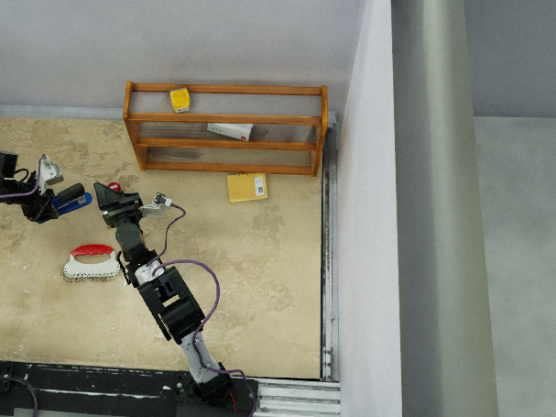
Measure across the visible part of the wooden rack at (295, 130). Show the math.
True size ~ 49.5 cm
Opposite edges: (125, 127), (325, 131)
Apparent size = sqrt((325 - 125)**2 + (131 - 127)**2) = 200 px
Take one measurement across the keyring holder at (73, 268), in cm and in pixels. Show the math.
True size ~ 8.6 cm
Opposite edges: (91, 244), (91, 276)
Apparent size = 276 - 244 = 32 px
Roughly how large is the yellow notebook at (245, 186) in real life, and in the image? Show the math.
True size ~ 10.2 cm
Opposite edges: (229, 188), (266, 184)
Apparent size = sqrt((266 - 229)**2 + (188 - 184)**2) = 37 px
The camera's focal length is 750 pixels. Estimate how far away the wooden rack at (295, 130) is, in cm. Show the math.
Depth = focal length * true size / apparent size = 750 * 49.5 / 200 = 185.6 cm
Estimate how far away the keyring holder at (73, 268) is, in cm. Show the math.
Depth = focal length * true size / apparent size = 750 * 8.6 / 32 = 201.6 cm
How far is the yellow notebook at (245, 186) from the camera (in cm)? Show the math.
Depth = focal length * true size / apparent size = 750 * 10.2 / 37 = 206.8 cm
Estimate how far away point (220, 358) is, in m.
1.864
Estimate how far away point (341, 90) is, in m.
2.030
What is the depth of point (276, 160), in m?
2.068
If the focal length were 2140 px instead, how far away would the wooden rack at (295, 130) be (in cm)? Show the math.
Depth = focal length * true size / apparent size = 2140 * 49.5 / 200 = 529.6 cm
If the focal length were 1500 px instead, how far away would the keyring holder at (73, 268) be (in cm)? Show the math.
Depth = focal length * true size / apparent size = 1500 * 8.6 / 32 = 403.1 cm
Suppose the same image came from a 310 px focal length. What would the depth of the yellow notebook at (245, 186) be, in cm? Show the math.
Depth = focal length * true size / apparent size = 310 * 10.2 / 37 = 85.5 cm
